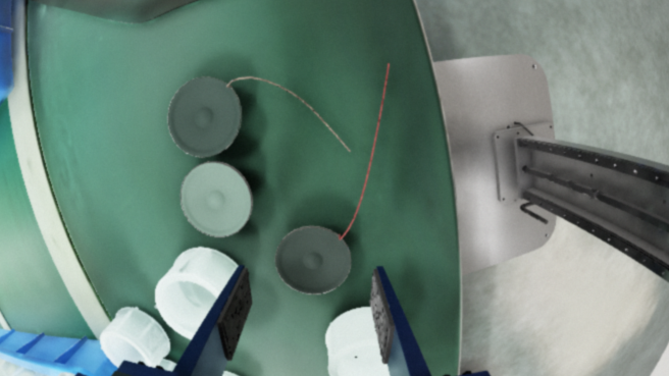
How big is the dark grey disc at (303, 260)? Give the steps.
Actual size ≈ 5.1 cm
Edges: (275, 260), (350, 260)
Size in pixels = 350 - 275 = 75 px
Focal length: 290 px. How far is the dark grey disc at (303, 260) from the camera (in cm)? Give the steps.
Distance from the camera = focal length · actual size / size in pixels = 290 · 5.1 / 75 = 19.7 cm
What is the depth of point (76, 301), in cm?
23.3
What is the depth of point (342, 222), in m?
0.206
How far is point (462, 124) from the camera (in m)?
0.567
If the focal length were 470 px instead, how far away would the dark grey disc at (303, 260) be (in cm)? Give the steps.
Distance from the camera = focal length · actual size / size in pixels = 470 · 5.1 / 75 = 32.0 cm
